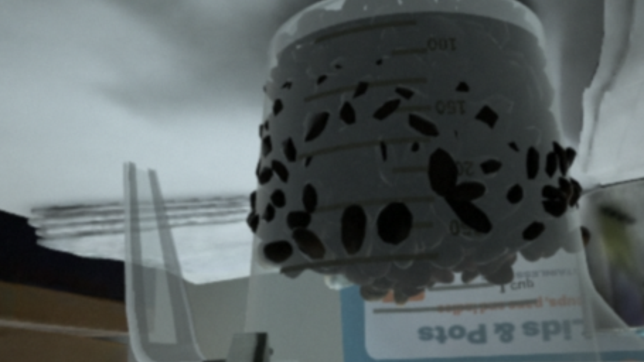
the spot at pixel (33, 205) ↔ the clear measuring cup at (525, 289) distance = 308 mm.
the spot at pixel (4, 345) behind the spot at pixel (33, 205) (depth) = 473 mm.
the spot at pixel (4, 345) → the spot at pixel (312, 125) length = 808 mm.
the clear measuring cup at (525, 289) camera distance = 156 mm.
